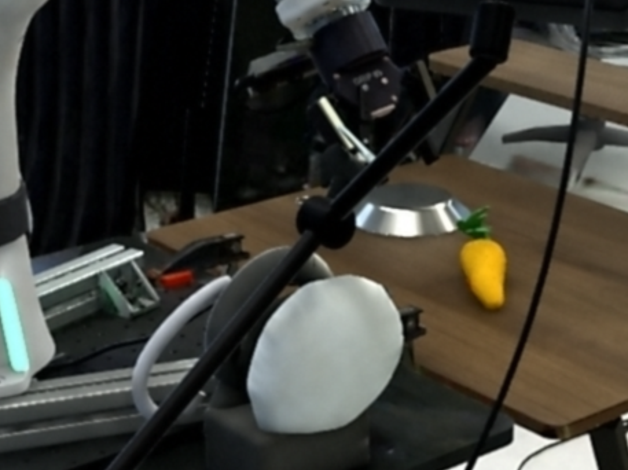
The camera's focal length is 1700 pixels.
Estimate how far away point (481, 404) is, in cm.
141.8
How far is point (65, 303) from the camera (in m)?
1.542
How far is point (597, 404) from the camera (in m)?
1.431
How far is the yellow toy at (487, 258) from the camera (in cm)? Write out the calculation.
Real size ≈ 4.3 cm
Edge pixels: (462, 265), (504, 254)
Apparent size = √((504 - 462)² + (265 - 254)²) = 43 px
Distance from the camera = focal length · real size / apparent size = 1700 · 4.3 / 43 = 170.0 cm
